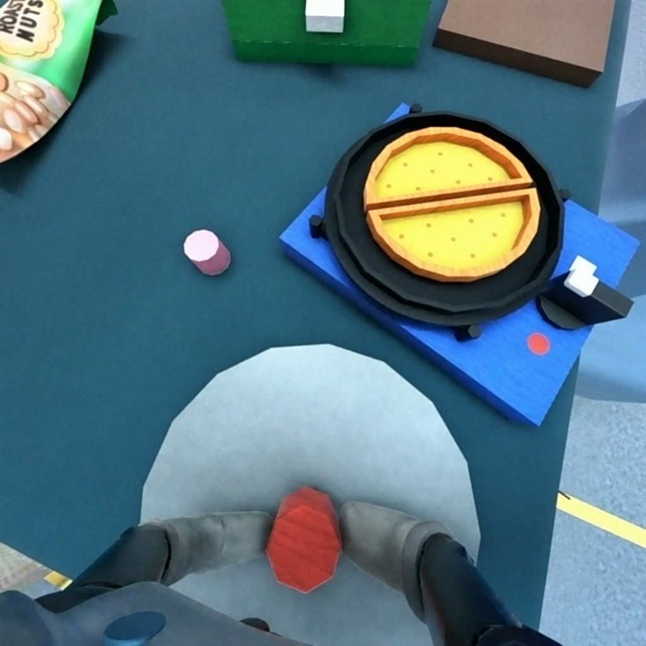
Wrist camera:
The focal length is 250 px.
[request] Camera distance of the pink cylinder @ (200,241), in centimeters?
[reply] 18.2 cm
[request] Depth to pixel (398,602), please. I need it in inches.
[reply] 4.4 in
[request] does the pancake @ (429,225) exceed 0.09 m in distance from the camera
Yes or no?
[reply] Yes
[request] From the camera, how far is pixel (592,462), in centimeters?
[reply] 85.0 cm
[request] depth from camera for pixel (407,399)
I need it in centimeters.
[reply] 13.2 cm
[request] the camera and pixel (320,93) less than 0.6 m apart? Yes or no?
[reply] Yes
